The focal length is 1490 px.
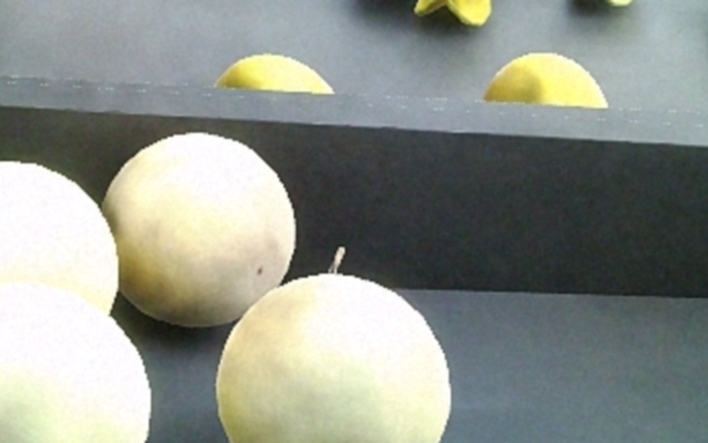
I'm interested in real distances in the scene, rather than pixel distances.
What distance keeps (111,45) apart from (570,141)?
0.350m

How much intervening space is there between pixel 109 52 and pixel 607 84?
1.023 feet

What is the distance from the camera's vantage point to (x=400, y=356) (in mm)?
451

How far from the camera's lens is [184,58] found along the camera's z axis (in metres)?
0.880

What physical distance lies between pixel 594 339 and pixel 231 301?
0.162 meters

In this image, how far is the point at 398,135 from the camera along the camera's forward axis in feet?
2.002

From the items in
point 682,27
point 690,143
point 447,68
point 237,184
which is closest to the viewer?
point 237,184

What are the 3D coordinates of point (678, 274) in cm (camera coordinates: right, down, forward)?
(14.5, 2.4, 67.4)

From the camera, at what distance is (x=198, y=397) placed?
20.77 inches

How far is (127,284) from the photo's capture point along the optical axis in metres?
0.545

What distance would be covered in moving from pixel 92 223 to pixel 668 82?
1.828ft

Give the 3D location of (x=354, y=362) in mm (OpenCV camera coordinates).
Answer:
(0, 42, 443)

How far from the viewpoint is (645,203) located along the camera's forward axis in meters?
0.653

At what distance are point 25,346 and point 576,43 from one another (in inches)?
26.55

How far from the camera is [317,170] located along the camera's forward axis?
608 millimetres

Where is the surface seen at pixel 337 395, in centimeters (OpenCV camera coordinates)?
(-0.5, 5.1, 44.0)

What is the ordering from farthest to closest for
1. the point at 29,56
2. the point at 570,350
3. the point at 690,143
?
1. the point at 29,56
2. the point at 690,143
3. the point at 570,350

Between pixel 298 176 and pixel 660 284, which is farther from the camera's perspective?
pixel 660 284

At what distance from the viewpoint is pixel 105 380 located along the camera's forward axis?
16.50 inches

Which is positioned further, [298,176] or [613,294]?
[613,294]

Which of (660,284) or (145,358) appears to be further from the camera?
(660,284)

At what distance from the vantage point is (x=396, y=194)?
2.042 feet

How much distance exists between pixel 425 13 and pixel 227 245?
498 mm
